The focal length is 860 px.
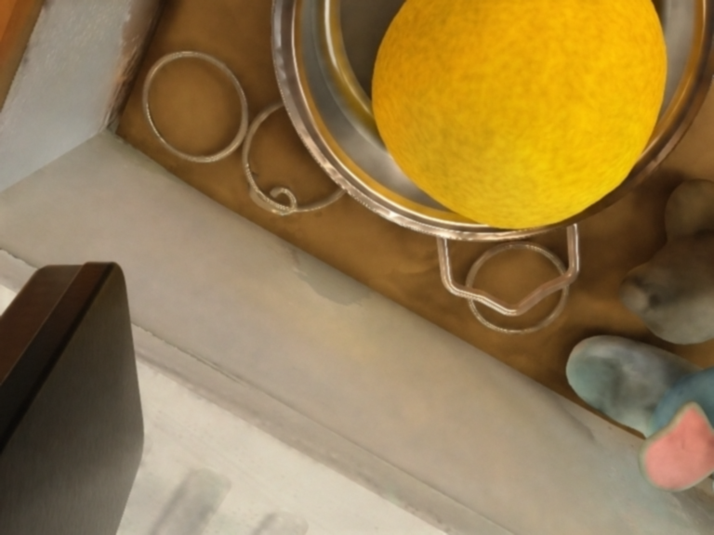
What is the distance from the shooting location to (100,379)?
7.1cm

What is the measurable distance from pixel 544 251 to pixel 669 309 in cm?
4.2

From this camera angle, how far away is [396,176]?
224 mm

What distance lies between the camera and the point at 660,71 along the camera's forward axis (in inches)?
6.87

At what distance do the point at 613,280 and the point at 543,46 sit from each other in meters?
0.11

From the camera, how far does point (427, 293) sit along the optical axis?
0.26m

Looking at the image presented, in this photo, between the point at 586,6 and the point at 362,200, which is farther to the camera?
the point at 362,200

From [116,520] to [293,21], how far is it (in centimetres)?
14.2

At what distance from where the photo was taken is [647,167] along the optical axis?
0.671ft

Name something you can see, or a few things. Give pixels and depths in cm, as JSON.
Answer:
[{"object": "blue grey toy", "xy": [675, 425], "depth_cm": 21.2}, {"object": "curved metal rods", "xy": [470, 302], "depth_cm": 25.6}]

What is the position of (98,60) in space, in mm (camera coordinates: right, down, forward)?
(-62, -49, 204)

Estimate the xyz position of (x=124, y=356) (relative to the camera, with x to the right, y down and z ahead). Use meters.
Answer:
(-0.021, 0.008, 0.078)

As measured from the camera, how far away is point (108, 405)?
73 millimetres

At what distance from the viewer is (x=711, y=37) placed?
188 mm

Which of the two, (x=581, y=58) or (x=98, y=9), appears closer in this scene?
(x=581, y=58)

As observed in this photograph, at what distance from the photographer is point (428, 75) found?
173 mm

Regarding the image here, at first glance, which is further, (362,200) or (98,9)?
(362,200)
